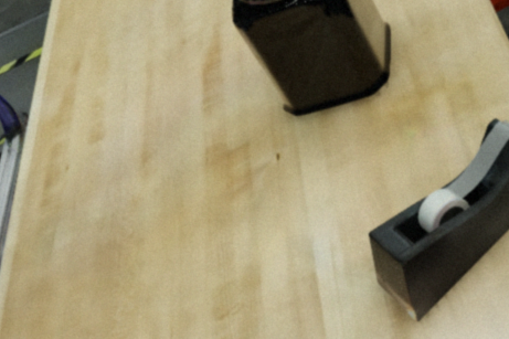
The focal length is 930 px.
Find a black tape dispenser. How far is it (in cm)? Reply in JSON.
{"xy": [416, 266], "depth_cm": 70.7}
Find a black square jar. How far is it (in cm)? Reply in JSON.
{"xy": [333, 46], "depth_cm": 89.7}
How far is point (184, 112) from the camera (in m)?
1.060
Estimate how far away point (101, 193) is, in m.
1.022
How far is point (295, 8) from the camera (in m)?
0.867
